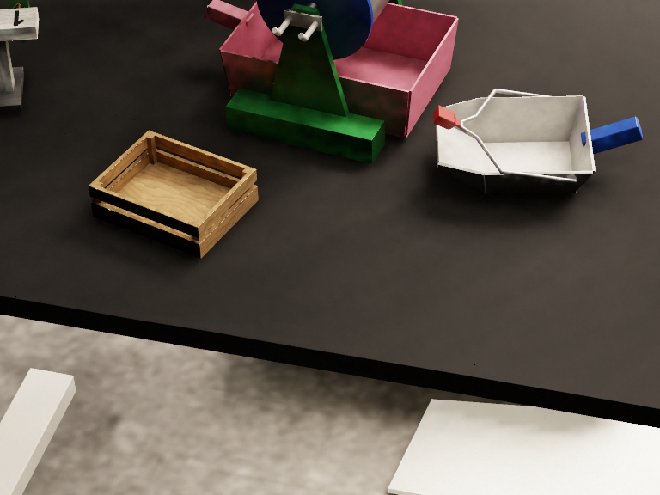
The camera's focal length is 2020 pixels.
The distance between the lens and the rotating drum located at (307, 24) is 1.72 m.
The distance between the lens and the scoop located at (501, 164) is 1.75 m.
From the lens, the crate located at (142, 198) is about 1.73 m away.
